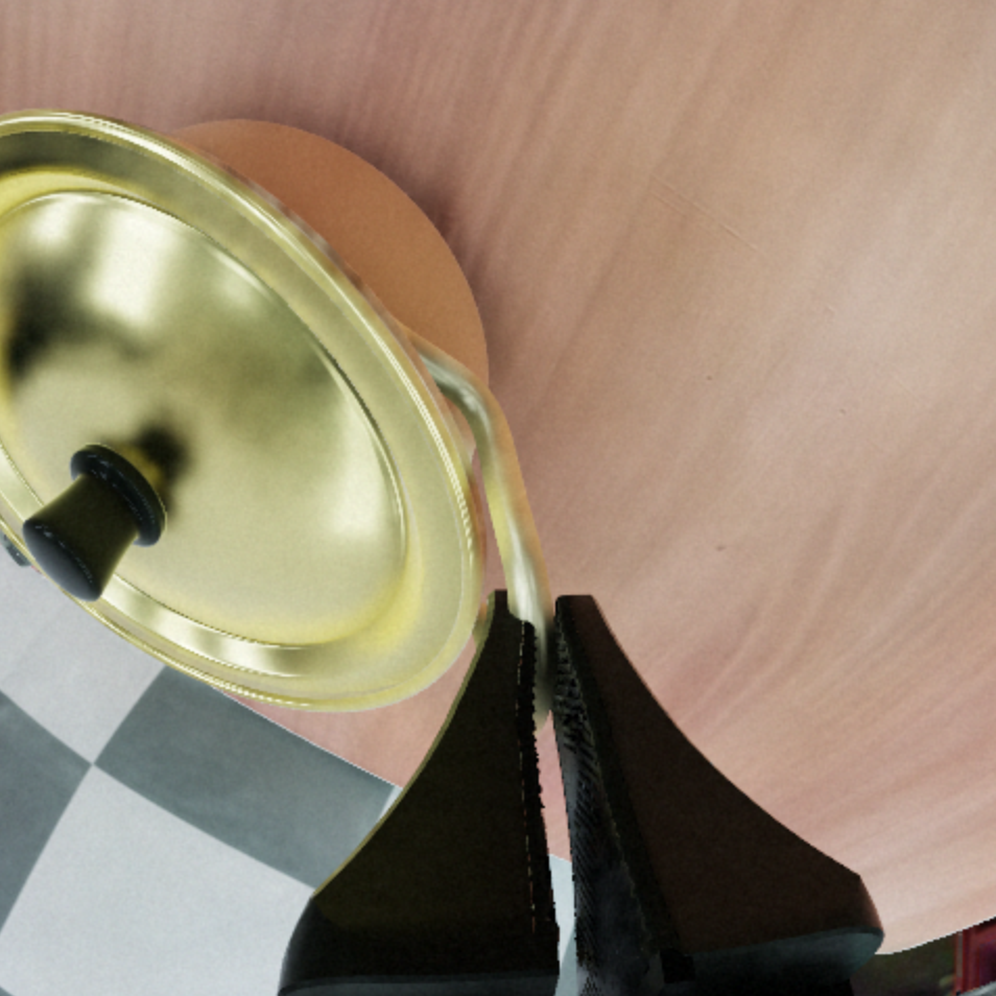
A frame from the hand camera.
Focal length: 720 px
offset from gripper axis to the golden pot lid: left 63 millimeters, up 19 millimeters
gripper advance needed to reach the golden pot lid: 29 millimeters
